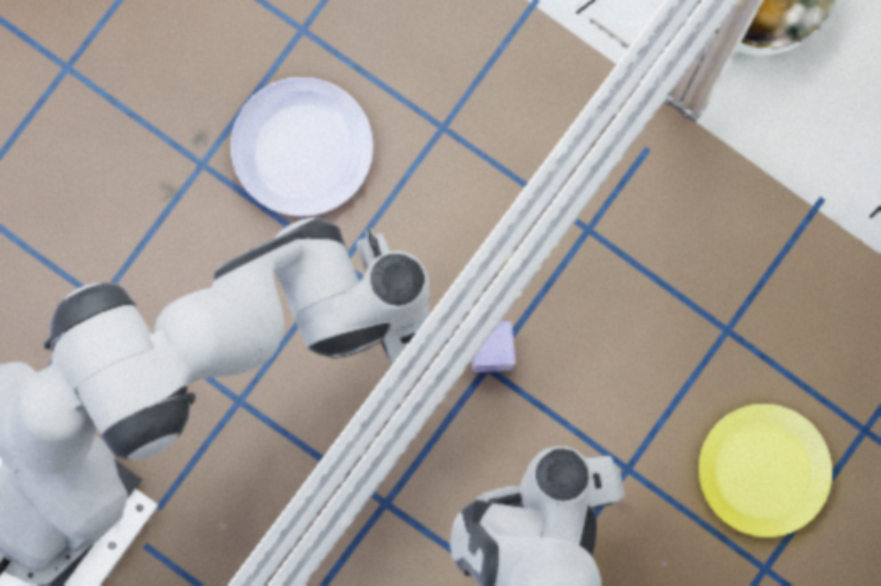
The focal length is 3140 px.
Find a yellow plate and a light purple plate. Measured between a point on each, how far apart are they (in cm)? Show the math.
Yellow plate: at (757, 479), depth ≈ 440.7 cm
Light purple plate: at (295, 165), depth ≈ 449.3 cm
Gap across the image ≈ 78.5 cm
Depth gap = 449.3 − 440.7 = 8.6 cm
Distance = √(gap across the image² + depth gap²) = √(78.5² + 8.6²) = 79.0 cm
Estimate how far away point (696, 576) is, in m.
4.382
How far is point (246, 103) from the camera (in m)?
4.481
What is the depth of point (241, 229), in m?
4.477
